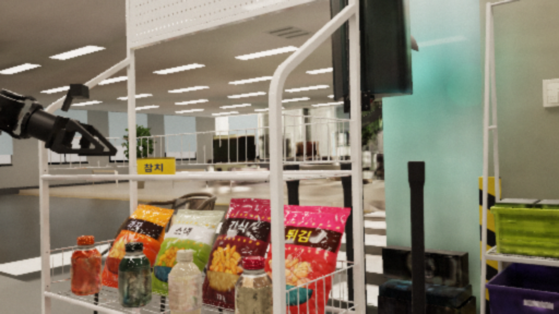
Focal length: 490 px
Question: Check the length of the black capped bottle at (135, 291). (Unit: inches)
Answer: It measures roughly 4.3 inches.

Question: Tell me the width of the black capped bottle at (135, 291) in the real world. (Unit: inches)
Answer: 2.6 inches

Question: Pick the nearer of the white wire rack at (275, 165) and the orange bottle at (82, 276).
Answer: The white wire rack is closest.

Question: Need depth of the beige bottle at (187, 293) from the camera. (Unit: inches)
Answer: 35.8 inches.

Question: I need the length of the orange bottle at (82, 276). (Unit: inches)
Answer: around 4.4 inches

Question: Tell me the distance from the viewpoint to the black capped bottle at (135, 291). (Unit: inches)
Answer: 39.4 inches or so.

